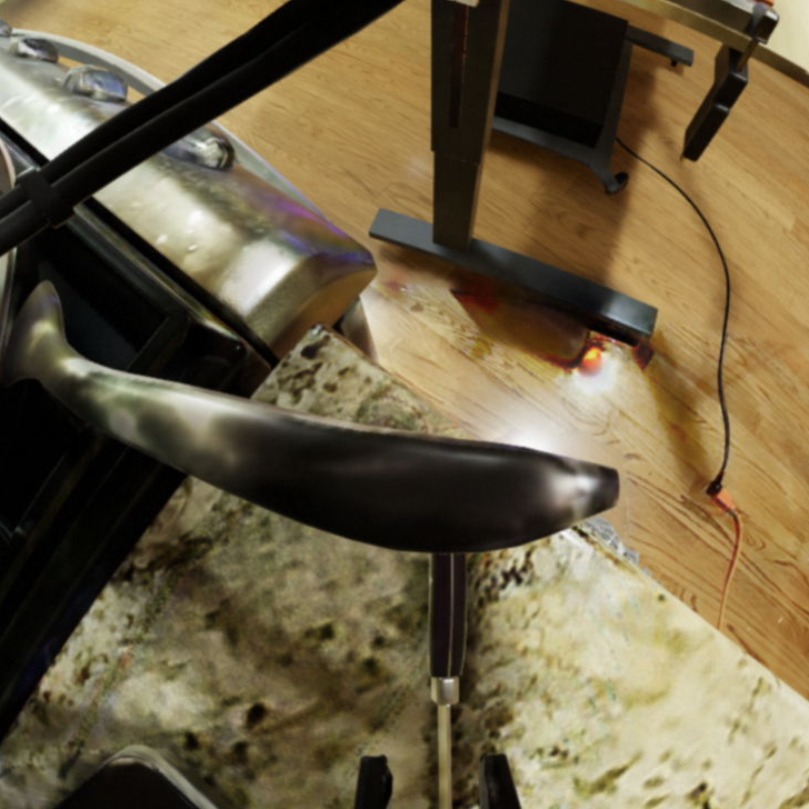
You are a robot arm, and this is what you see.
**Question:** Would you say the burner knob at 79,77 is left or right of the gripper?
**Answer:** left

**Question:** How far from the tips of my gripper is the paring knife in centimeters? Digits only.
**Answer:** 7.3

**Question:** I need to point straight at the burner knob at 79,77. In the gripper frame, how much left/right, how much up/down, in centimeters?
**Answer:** 22.5 left; 32.4 up

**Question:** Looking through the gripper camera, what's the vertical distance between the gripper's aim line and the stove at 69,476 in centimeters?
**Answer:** 7.6 up

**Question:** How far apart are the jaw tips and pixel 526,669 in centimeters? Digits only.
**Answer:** 8.7

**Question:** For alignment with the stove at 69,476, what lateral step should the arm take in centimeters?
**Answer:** 15.2 left

